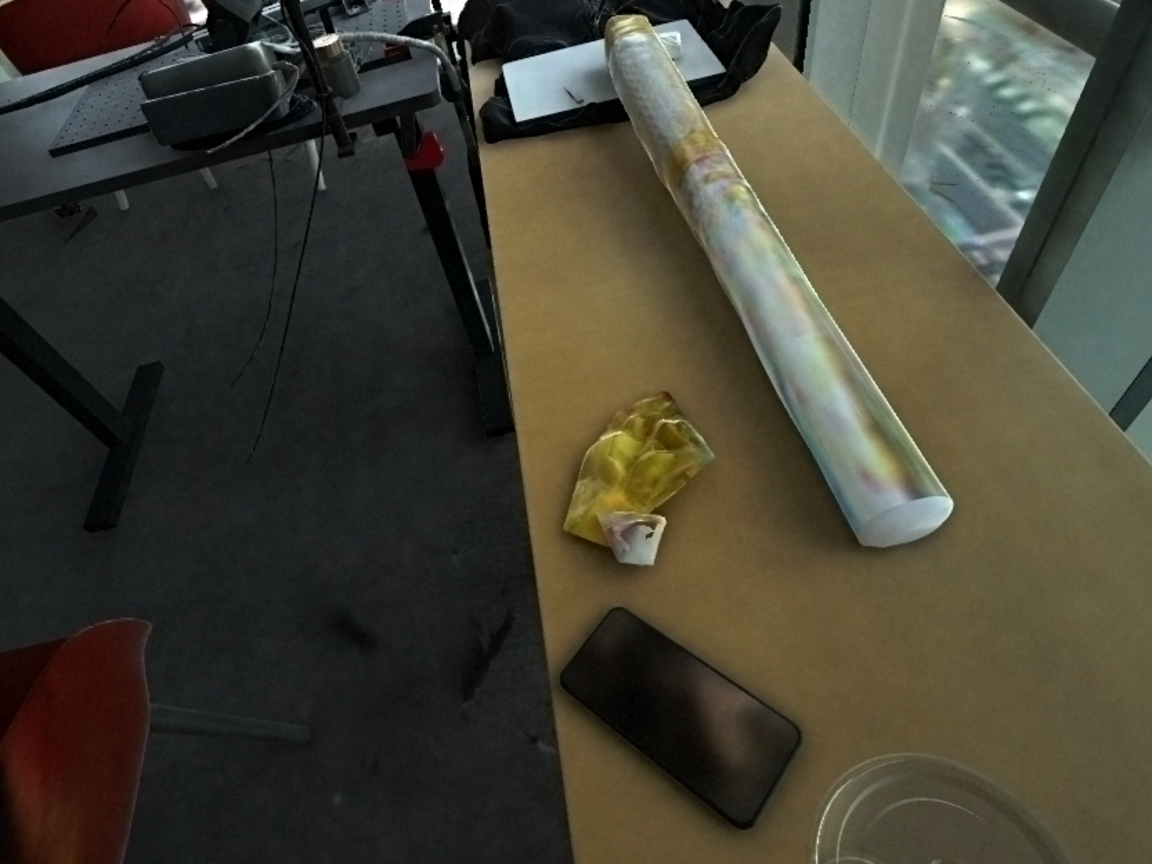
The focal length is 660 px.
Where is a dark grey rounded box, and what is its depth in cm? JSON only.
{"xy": [186, 115], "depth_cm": 94.4}
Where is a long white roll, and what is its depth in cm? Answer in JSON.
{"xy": [873, 506], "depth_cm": 45.0}
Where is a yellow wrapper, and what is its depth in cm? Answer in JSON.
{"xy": [635, 452], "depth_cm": 55.3}
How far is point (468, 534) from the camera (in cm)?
144.4
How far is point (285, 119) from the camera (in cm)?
97.6
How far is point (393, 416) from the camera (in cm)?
170.7
